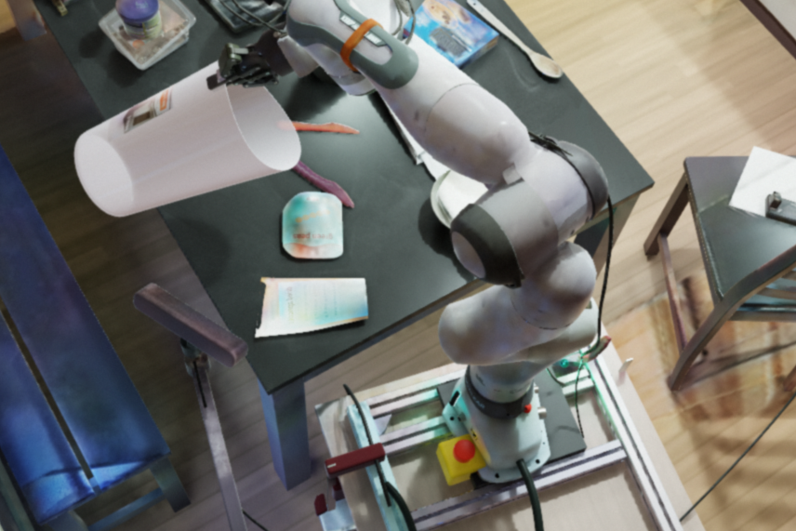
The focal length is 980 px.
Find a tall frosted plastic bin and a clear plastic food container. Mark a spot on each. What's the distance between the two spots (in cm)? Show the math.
Tall frosted plastic bin: at (226, 126), depth ≈ 159.5 cm
Clear plastic food container: at (172, 15), depth ≈ 212.5 cm
Offset in the image plane ≈ 40.9 cm
Depth offset = 212.5 - 159.5 = 53.0 cm
Total distance = √(offset in the image plane² + depth offset²) = √(40.9² + 53.0²) = 66.9 cm
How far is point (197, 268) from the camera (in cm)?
192.6
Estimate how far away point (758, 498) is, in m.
2.65
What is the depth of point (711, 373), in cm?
280.3
